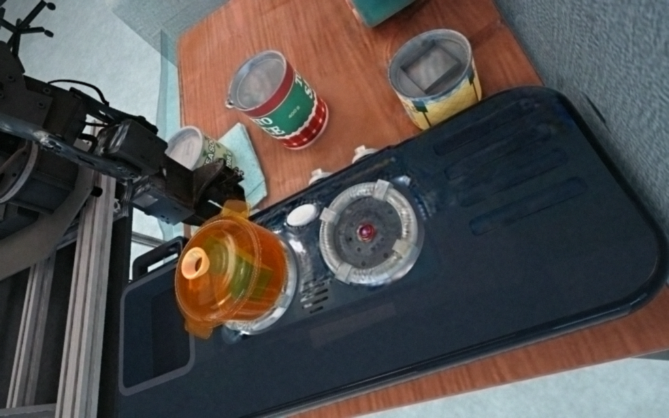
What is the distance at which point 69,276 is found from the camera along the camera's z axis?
543 mm

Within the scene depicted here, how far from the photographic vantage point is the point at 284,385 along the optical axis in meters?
0.297

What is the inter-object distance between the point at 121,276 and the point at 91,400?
5.67 inches

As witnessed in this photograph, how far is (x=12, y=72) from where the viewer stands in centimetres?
25.8

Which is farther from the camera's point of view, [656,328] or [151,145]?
[151,145]

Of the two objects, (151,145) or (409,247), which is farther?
(151,145)

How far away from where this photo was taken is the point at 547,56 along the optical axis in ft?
1.021

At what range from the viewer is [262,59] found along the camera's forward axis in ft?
1.251

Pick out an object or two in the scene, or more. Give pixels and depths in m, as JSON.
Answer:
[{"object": "tomato sauce can", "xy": [290, 108], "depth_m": 0.368}, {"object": "orange clear container", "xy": [268, 277], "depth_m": 0.295}]

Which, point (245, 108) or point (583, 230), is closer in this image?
point (583, 230)

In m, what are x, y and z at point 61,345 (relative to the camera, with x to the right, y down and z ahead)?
(-0.357, 0.179, 0.502)

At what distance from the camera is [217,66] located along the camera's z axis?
54.9cm

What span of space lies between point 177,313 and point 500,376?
32.4 cm

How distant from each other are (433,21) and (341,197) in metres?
0.219

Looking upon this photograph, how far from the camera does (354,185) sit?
0.318m

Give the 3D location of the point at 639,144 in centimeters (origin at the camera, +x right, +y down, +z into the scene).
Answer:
(17.8, -3.8, 22.4)

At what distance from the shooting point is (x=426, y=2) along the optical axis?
40.5 centimetres

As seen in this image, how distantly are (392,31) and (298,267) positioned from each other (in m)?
0.274
